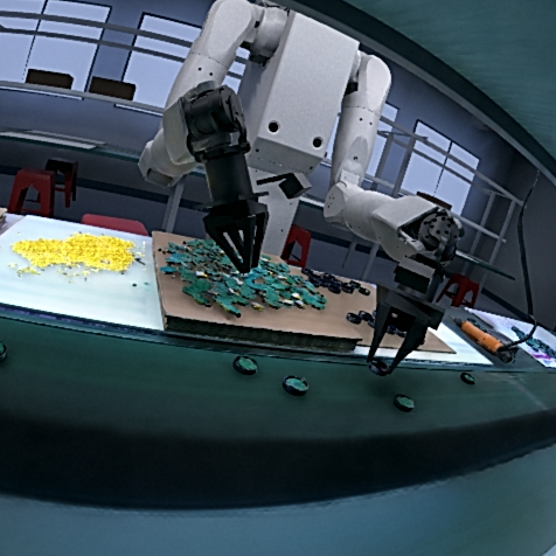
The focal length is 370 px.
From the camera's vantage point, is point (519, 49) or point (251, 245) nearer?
point (519, 49)

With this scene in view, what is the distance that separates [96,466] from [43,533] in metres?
0.072

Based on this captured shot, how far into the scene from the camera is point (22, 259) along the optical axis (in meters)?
0.465

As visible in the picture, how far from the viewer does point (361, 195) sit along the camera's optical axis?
761 mm

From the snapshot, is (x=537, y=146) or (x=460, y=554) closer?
(x=460, y=554)

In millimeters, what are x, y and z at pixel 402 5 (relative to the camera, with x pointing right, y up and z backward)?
(125, 258, -275)

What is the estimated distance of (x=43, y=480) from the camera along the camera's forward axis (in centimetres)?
19.4

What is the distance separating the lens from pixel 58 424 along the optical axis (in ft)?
0.813

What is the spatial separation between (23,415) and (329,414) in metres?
0.315

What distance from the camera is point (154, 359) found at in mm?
387

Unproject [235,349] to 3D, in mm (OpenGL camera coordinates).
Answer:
(-54, -91, -462)

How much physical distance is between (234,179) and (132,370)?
0.262m

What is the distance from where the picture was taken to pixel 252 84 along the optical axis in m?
0.943

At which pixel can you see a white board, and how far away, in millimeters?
(134, 307), 460 millimeters

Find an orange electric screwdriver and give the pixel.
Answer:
[490, 345]

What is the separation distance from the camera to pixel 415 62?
0.358m

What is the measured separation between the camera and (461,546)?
25.0 centimetres

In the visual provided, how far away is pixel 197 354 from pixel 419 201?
0.441 meters

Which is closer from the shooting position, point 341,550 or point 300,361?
point 341,550
